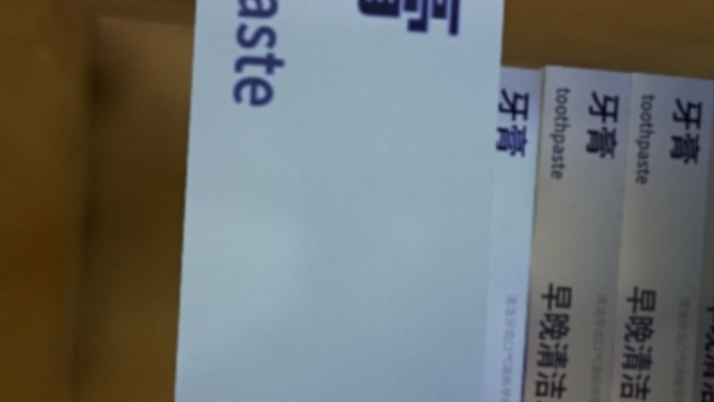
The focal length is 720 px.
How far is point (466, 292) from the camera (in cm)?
11.5
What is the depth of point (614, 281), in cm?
39.9
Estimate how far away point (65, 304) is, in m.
0.465
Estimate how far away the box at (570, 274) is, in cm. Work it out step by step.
True size ≈ 5.1 cm
Opposite edges: (528, 272), (617, 277)
Size in the image = √((617 - 528)² + (277 - 272)²) = 89 px
Distance = focal length × true size / size in the image = 720 × 5.1 / 89 = 41.3 cm
